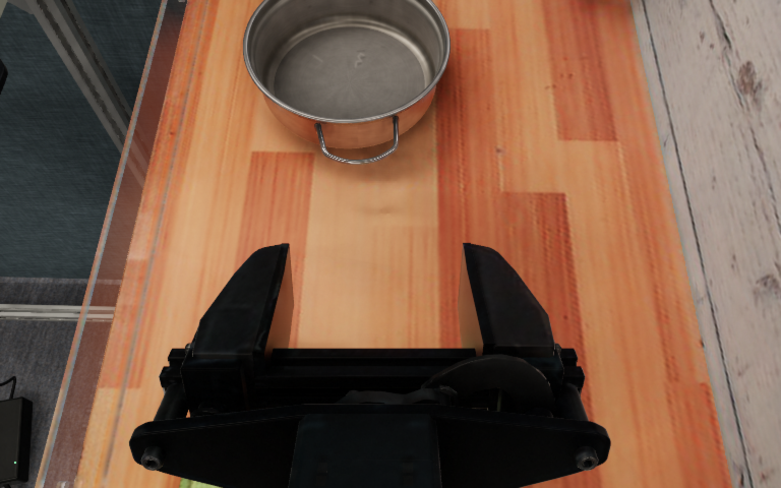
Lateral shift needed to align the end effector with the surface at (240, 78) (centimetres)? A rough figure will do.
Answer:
Left 7 centimetres.
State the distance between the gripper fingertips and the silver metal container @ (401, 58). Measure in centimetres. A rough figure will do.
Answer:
18 centimetres.
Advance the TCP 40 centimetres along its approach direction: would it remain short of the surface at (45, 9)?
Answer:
No.
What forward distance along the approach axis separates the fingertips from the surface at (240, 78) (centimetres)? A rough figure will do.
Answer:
17 centimetres.
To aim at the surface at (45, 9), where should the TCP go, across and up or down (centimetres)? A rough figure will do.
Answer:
Left 23 centimetres; up 3 centimetres.
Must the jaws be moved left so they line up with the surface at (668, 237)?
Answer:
No.
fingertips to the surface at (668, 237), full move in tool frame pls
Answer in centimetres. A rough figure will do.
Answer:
Right 13 centimetres; down 4 centimetres; forward 9 centimetres.
